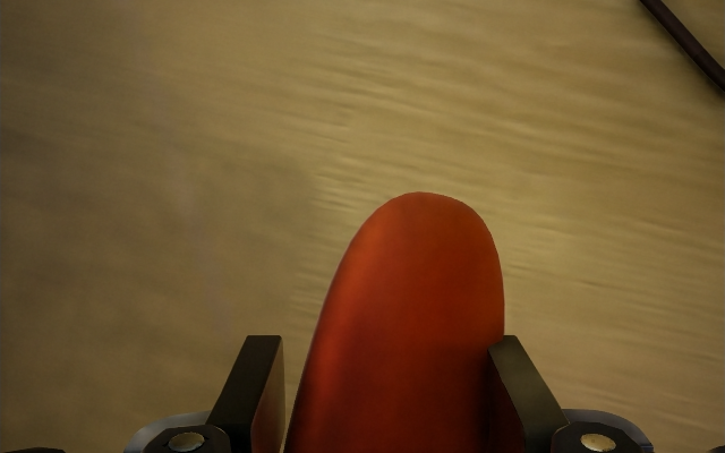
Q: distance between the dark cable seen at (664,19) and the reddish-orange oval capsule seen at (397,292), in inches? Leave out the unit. 7.5
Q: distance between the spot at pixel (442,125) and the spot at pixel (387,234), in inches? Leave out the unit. 4.6
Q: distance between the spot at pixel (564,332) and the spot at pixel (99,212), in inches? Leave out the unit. 6.5
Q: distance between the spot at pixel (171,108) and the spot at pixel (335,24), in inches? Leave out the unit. 2.8
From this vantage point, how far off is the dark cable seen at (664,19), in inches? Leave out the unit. 9.6
